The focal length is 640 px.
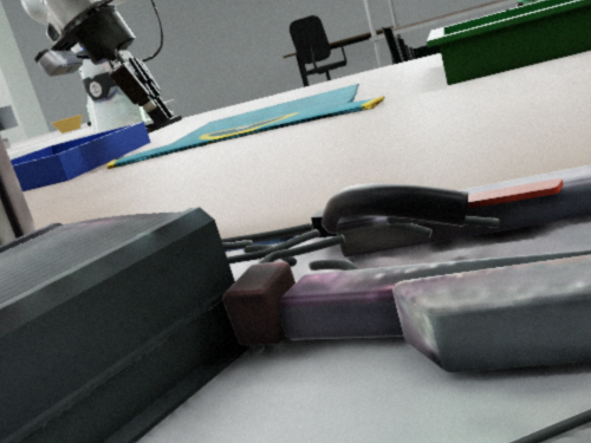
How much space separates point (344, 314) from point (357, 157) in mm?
324

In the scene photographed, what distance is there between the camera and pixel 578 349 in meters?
0.188

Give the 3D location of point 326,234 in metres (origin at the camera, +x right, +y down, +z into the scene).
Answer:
(0.018, 0.008, 0.379)

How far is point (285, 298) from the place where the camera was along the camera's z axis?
0.833 feet

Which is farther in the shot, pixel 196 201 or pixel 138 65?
pixel 138 65

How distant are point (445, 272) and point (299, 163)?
0.373 meters

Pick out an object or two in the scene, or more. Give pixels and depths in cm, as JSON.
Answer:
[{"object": "grey rectangular block", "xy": [510, 330], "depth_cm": 19.2}, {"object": "box", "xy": [64, 158], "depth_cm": 99.5}, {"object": "tub", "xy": [512, 39], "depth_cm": 81.4}, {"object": "dark red block", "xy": [262, 326], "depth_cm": 25.0}]

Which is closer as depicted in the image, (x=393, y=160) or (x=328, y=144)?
(x=393, y=160)

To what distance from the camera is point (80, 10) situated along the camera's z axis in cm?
91.8

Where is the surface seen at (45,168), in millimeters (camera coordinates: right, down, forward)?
(-384, -82, 996)

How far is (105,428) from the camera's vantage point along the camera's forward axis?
0.218m

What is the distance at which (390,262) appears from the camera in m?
0.312

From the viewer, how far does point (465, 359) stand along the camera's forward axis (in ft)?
0.654

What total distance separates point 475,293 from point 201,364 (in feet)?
0.366

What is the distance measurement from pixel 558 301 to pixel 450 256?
0.113 meters

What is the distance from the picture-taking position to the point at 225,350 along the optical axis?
0.260 metres

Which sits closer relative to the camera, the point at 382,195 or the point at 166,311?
the point at 166,311

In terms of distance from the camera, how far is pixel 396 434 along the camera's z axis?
18.3cm
